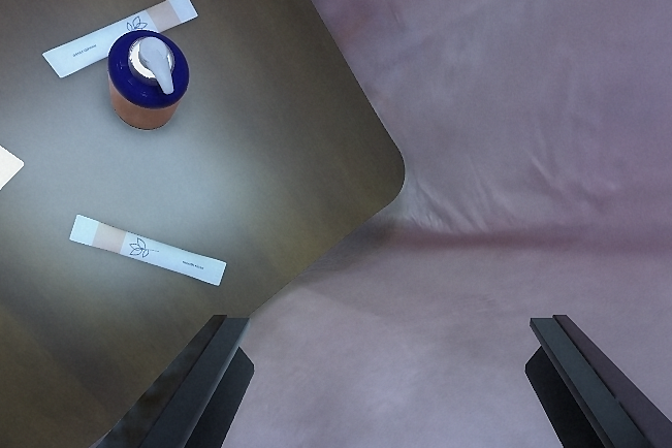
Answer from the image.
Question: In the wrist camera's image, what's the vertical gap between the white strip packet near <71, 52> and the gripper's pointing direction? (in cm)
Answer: 11.1 up

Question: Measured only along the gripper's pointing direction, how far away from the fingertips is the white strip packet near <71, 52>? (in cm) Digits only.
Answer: 32.5

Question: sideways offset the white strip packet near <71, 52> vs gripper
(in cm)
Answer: 28.2 to the left

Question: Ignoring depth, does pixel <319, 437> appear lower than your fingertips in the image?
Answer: yes

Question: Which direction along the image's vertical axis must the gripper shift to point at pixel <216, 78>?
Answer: up

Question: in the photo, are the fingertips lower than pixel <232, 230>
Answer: yes

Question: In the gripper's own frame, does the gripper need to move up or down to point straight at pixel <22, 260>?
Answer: down

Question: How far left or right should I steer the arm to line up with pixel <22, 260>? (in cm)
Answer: 32.8 to the left

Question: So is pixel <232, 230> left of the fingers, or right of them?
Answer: left

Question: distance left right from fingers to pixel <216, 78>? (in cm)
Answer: 17.2 to the left

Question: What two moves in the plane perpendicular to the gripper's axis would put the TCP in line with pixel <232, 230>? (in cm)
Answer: 16.2 to the left, 6.5 down

